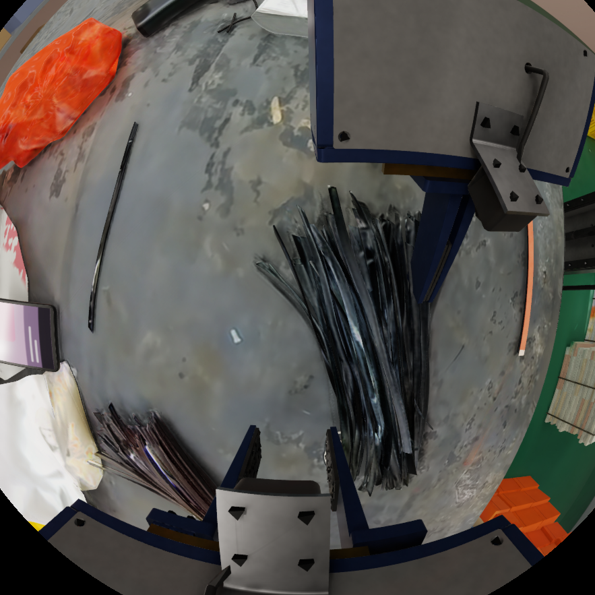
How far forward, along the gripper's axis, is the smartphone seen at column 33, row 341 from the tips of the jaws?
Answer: 0.8 inches
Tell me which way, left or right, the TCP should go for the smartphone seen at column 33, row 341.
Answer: left
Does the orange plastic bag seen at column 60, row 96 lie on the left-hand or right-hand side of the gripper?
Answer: left
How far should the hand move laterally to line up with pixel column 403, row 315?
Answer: 3.1 inches right
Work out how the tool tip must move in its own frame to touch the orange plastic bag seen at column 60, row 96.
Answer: 11.6 inches left, 12.6 inches up, 0.5 inches forward
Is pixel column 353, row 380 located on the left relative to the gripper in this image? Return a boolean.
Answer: false
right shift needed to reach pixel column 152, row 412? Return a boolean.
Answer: false
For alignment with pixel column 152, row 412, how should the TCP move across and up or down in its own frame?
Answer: 5.0 inches left, 0.6 inches down
